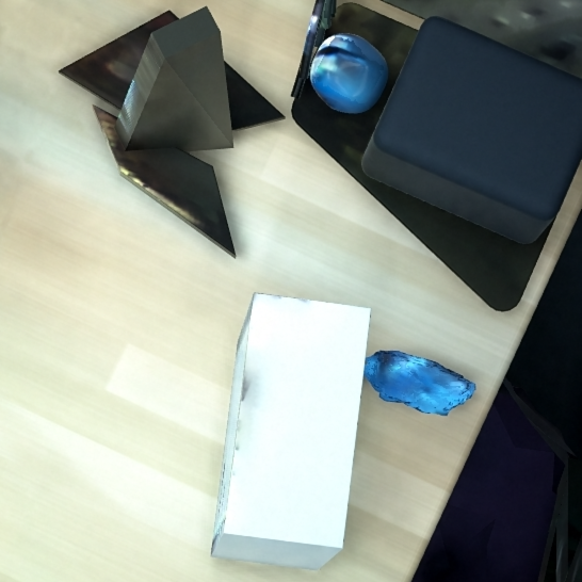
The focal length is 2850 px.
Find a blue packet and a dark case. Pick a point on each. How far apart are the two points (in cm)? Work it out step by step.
Blue packet: pixel (442, 384), depth ~ 147.0 cm
Dark case: pixel (497, 142), depth ~ 140.8 cm
Offset across the image ~ 12.3 cm
Depth offset = 147.0 - 140.8 = 6.2 cm
Distance = sqrt(offset across the image**2 + depth offset**2) = sqrt(12.3**2 + 6.2**2) = 13.8 cm
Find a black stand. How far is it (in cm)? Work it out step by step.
Location: (183, 87)
Edge pixels: (125, 179), (254, 88)
Span in pixels = sqrt((254 - 125)**2 + (179 - 88)**2) = 158 px
Physical span ~ 8.3 cm
Distance from the camera = focal length * physical span / span in pixels = 2850 * 8.3 / 158 = 149.7 cm
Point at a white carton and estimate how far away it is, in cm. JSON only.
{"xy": [322, 343], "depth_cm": 131.5}
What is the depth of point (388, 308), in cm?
148.1
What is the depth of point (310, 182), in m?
1.490
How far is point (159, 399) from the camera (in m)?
1.470
